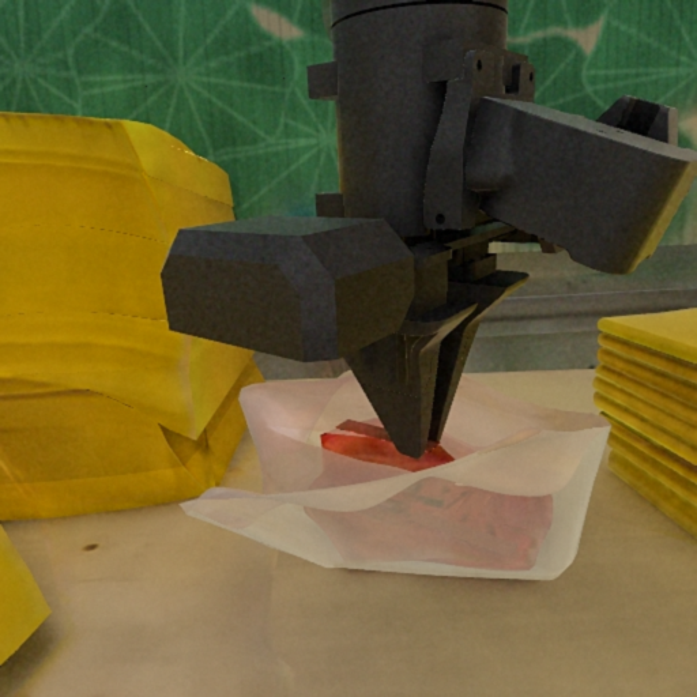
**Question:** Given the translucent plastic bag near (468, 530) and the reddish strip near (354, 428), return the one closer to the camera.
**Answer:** translucent plastic bag

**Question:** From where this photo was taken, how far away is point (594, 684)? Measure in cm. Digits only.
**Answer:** 17.0

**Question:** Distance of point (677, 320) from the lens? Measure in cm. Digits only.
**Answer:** 28.9

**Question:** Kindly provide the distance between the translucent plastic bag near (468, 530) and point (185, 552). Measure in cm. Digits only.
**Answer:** 13.5

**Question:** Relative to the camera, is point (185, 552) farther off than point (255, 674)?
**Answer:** Yes

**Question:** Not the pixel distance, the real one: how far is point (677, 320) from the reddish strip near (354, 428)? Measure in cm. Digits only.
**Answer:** 18.2

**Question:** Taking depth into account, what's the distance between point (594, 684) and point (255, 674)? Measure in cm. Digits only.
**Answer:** 10.7

